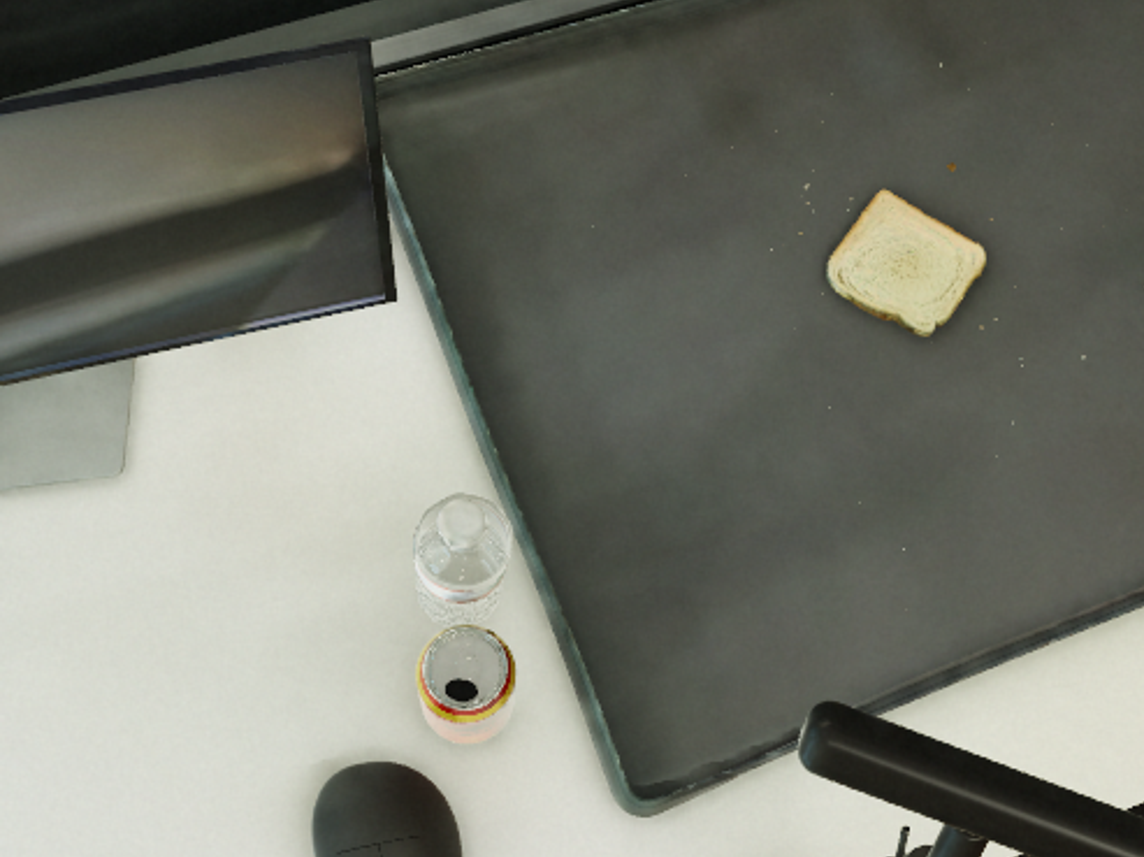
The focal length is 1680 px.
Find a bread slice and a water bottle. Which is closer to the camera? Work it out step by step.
Bread slice: at (927, 284), depth ≈ 136.5 cm
Water bottle: at (453, 584), depth ≈ 109.6 cm
Depths: 109.6 < 136.5
Closer: water bottle
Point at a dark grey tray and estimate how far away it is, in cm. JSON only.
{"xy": [739, 463], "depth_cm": 130.7}
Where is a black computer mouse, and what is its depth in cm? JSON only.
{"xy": [365, 837], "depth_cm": 112.7}
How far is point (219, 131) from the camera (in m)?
0.938
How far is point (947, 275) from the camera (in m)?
1.371
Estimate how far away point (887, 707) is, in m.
1.244
